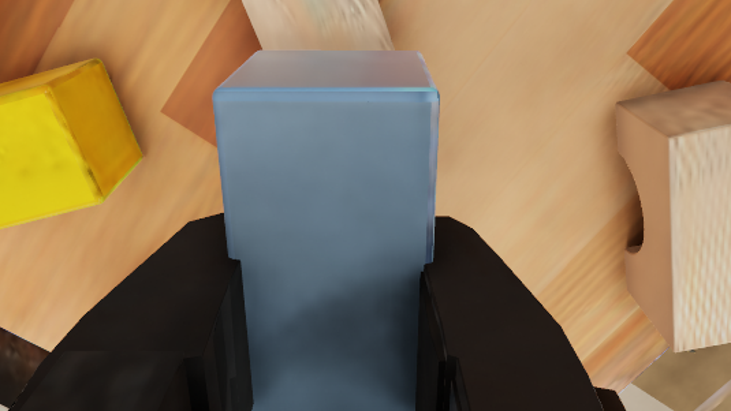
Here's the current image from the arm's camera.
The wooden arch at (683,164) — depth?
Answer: 13.2 centimeters
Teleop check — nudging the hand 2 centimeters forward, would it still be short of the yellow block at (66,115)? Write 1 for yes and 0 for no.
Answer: 1
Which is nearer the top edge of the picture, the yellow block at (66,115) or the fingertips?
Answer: the yellow block at (66,115)
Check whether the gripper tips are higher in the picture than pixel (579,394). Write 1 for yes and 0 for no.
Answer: 1
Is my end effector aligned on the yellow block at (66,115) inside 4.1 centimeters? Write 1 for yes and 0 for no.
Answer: 0
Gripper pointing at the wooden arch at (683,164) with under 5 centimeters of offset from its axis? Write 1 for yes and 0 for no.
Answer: 0
